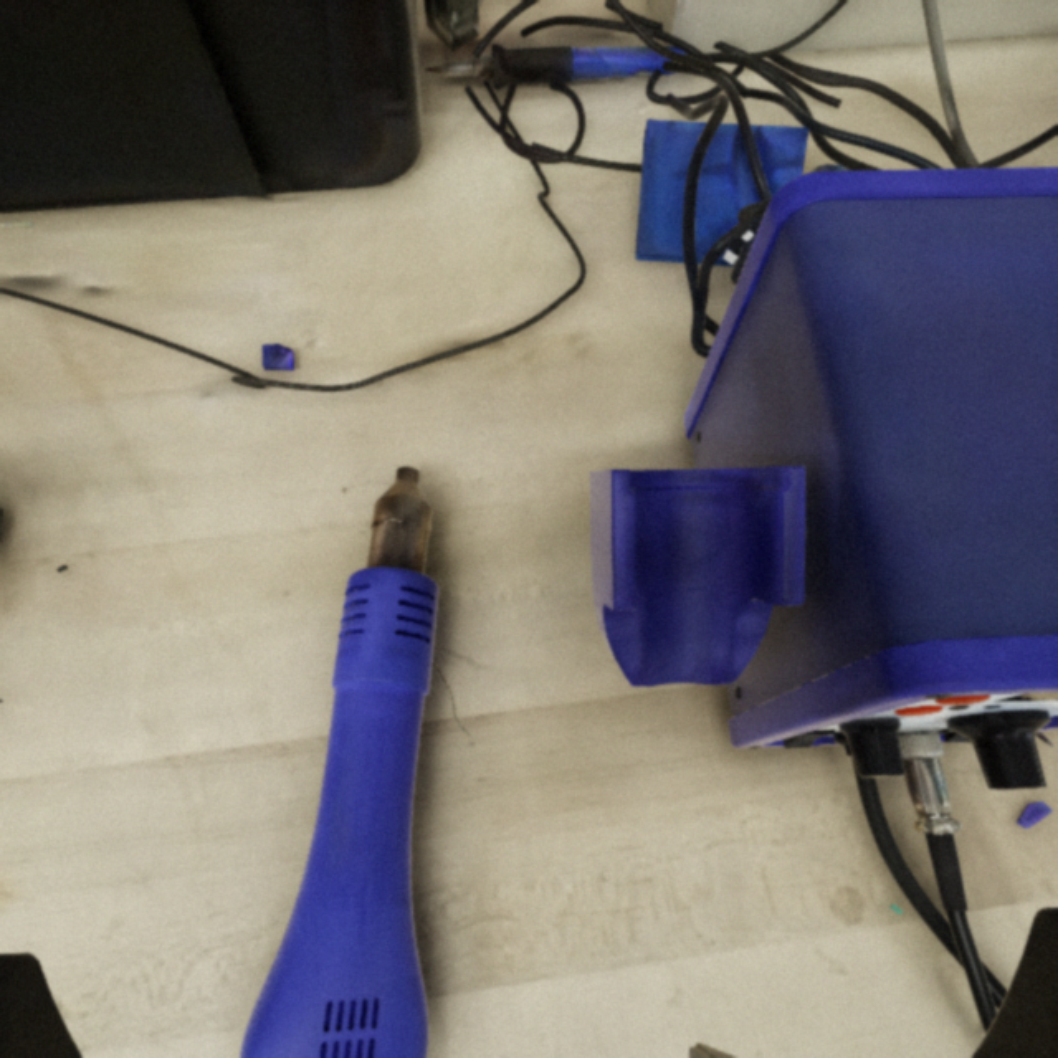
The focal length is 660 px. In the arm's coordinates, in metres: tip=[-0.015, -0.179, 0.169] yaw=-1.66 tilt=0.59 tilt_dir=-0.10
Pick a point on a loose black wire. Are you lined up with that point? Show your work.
Loose black wire: pixel (240, 379)
Spot straight below the gripper: (531, 955)
Offset right in the picture: about -0.129 m
Offset up in the picture: about 0.242 m
Picture right, in the arm's axes = (cos(yaw), sin(yaw)) = (cos(-1.66), sin(-1.66)) = (-0.089, -0.996)
Picture up, in the arm's axes = (-sin(yaw), cos(yaw)) = (0.996, -0.089)
Move = offset right * picture right + offset up * picture up = -0.129 * (-0.089, -0.996) + 0.242 * (0.996, -0.089) = (0.253, 0.107) m
Goal = tip + move = (-0.015, -0.179) + (0.253, 0.107) = (0.238, -0.072) m
Distance to move = sqrt(0.253^2 + 0.107^2) = 0.275 m
Lined up (within 0.02 m)? 0.275 >= 0.02, so no
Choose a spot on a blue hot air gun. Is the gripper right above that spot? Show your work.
Blue hot air gun: pixel (341, 997)
Spot straight below the gripper: (531, 955)
Offset right in the picture: about -0.057 m
Offset up in the picture: about -0.002 m
Picture right, in the arm's axes = (cos(yaw), sin(yaw)) = (cos(-1.66), sin(-1.66)) = (-0.089, -0.996)
Picture up, in the arm's axes = (-sin(yaw), cos(yaw)) = (0.996, -0.089)
Move = offset right * picture right + offset up * picture up = -0.057 * (-0.089, -0.996) + (-0.002) * (0.996, -0.089) = (0.003, 0.057) m
Goal = tip + move = (-0.015, -0.179) + (0.003, 0.057) = (-0.012, -0.122) m
Distance to move = sqrt(0.003^2 + 0.057^2) = 0.057 m
Lined up (within 0.02 m)? 0.057 >= 0.02, so no
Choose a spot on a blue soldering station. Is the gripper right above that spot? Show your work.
Blue soldering station: pixel (928, 300)
Spot straight below the gripper: (531, 955)
Offset right in the picture: about 0.112 m
Offset up in the picture: about 0.168 m
Picture right, in the arm's axes = (cos(yaw), sin(yaw)) = (cos(-1.66), sin(-1.66)) = (-0.089, -0.996)
Picture up, in the arm's axes = (-sin(yaw), cos(yaw)) = (0.996, -0.089)
Move = offset right * picture right + offset up * picture up = 0.112 * (-0.089, -0.996) + 0.168 * (0.996, -0.089) = (0.157, -0.127) m
Goal = tip + move = (-0.015, -0.179) + (0.157, -0.127) = (0.142, -0.306) m
Distance to move = sqrt(0.157^2 + (-0.127)^2) = 0.202 m
Lined up (within 0.02 m)? 0.202 >= 0.02, so no
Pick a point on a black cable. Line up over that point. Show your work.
Black cable: pixel (961, 934)
Spot straight below the gripper: (531, 955)
Offset right in the picture: about 0.138 m
Offset up in the picture: about 0.004 m
Picture right, in the arm's axes = (cos(yaw), sin(yaw)) = (cos(-1.66), sin(-1.66)) = (-0.089, -0.996)
Picture up, in the arm's axes = (-sin(yaw), cos(yaw)) = (0.996, -0.089)
Move = offset right * picture right + offset up * picture up = 0.138 * (-0.089, -0.996) + 0.004 * (0.996, -0.089) = (-0.008, -0.138) m
Goal = tip + move = (-0.015, -0.179) + (-0.008, -0.138) = (-0.023, -0.317) m
Distance to move = sqrt((-0.008)^2 + (-0.138)^2) = 0.138 m
Already lined up (within 0.02 m)? 0.138 >= 0.02, so no
